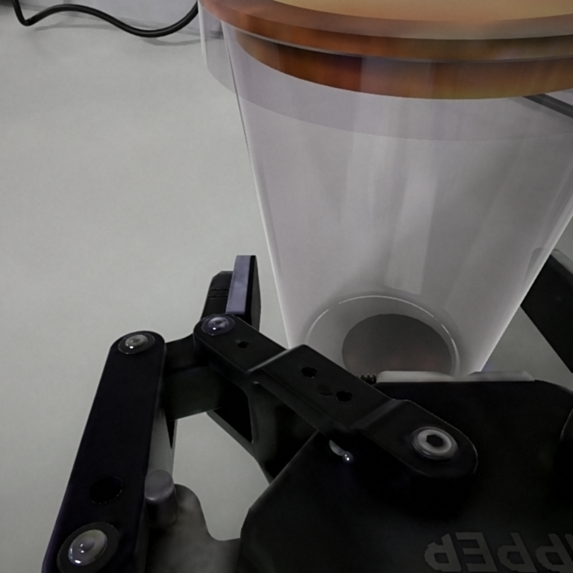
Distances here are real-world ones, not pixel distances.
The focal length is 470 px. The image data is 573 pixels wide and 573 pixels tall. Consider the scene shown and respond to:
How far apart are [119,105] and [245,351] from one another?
1.107 ft

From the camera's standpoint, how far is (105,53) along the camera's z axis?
46.0 centimetres

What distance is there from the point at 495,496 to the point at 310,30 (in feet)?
0.245

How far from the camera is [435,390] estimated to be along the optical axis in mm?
93

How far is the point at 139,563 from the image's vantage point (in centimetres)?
6.6

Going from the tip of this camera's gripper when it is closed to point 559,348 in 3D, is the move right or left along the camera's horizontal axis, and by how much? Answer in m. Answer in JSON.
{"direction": "right", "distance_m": 0.044}

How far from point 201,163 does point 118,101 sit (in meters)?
0.130

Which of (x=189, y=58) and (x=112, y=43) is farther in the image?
(x=112, y=43)

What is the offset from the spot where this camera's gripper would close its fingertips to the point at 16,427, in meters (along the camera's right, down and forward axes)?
(-0.135, 0.062, 0.011)

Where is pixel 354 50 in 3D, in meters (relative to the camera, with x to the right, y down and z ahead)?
(0.010, -0.034, 0.068)

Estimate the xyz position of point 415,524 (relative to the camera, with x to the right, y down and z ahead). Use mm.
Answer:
(18, 34, 68)

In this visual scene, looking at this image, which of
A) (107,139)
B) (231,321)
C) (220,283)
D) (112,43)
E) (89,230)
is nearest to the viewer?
(231,321)

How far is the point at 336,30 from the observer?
0.068m

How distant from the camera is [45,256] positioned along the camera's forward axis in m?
0.248

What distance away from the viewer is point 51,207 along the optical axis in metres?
0.279

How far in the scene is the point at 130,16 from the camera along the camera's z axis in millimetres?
518

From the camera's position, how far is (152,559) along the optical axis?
0.071 m

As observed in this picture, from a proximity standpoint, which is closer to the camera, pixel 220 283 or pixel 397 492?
pixel 397 492

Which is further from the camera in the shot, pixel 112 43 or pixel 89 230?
pixel 112 43

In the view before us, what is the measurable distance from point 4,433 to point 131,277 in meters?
0.086

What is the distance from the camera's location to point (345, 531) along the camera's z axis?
0.067 meters

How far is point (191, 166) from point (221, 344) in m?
0.224

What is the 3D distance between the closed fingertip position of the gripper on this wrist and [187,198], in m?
0.150

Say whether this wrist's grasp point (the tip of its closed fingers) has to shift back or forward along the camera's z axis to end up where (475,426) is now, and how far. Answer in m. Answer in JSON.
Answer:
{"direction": "back", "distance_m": 0.083}

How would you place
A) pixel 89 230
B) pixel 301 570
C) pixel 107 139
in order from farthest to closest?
pixel 107 139
pixel 89 230
pixel 301 570

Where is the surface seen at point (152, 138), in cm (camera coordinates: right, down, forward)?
(-9.4, -10.4, 33.3)

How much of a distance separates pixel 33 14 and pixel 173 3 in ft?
0.695
